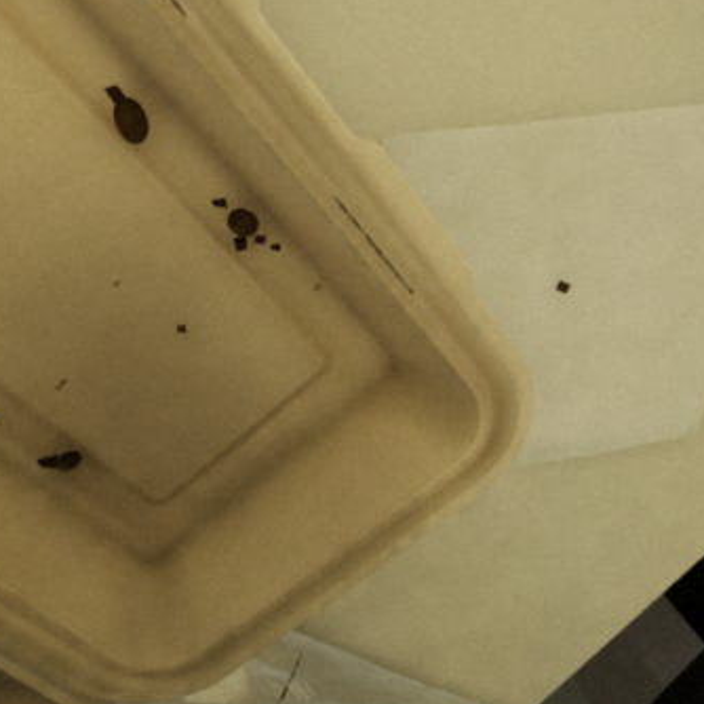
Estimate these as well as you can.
Q: How far does the spot at pixel (342, 565) sit from the spot at pixel (620, 197)? Measure in centimeters. Digits only.
A: 14.3
Q: What's the distance between the spot at pixel (152, 534) and the spot at pixel (667, 534)? Measure in centimeters. Digits only.
A: 21.2
Q: Camera-to-spot at pixel (620, 197) range? Measure in centimeters. Digits only.
A: 25.4
Q: Where along the depth axis is the spot at pixel (342, 565), counting from the camera? Measure in centimeters. Digits only.
A: 23.5
